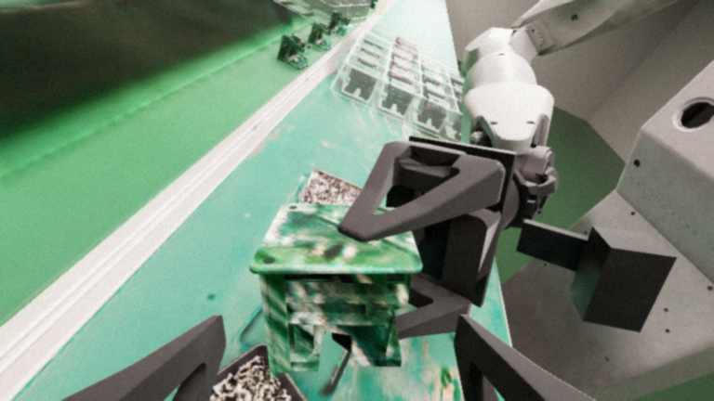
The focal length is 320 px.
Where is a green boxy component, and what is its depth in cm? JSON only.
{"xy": [323, 283], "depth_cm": 12.0}
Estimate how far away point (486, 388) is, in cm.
9.4
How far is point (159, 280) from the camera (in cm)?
28.7
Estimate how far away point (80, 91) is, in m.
0.432
